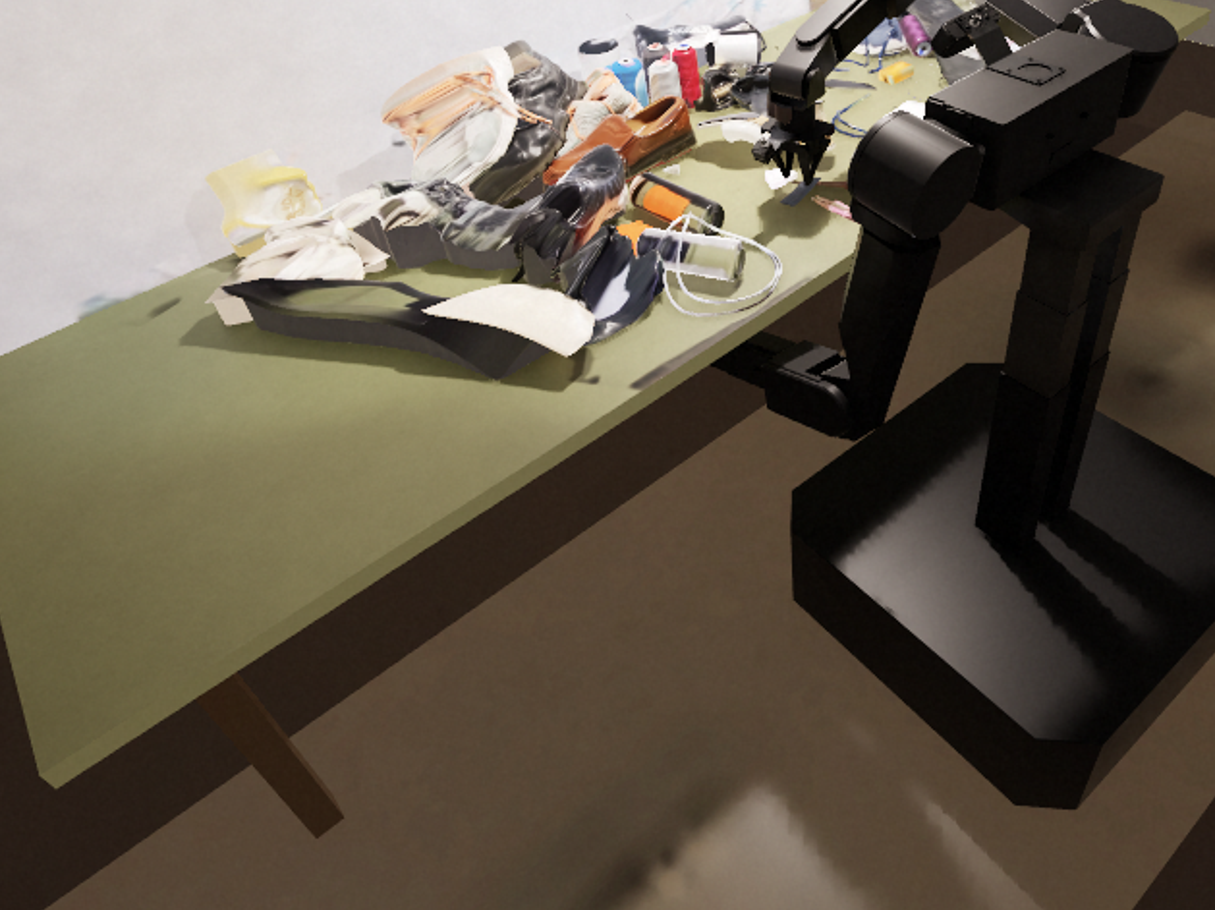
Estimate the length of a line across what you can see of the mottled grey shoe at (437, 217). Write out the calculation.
True size ≈ 13.0 cm
Opposite edges: (436, 260), (438, 180)
Size in pixels = √((438 − 436)² + (260 − 180)²) = 80 px
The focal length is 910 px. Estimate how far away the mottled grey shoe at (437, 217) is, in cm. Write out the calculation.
Distance from the camera = focal length × true size / size in pixels = 910 × 13.0 / 80 = 147.9 cm
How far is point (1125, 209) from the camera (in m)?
1.102
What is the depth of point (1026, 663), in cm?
133.5
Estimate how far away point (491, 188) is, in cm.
154.6
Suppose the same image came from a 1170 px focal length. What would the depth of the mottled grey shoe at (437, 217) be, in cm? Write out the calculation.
Distance from the camera = focal length × true size / size in pixels = 1170 × 13.0 / 80 = 190.1 cm
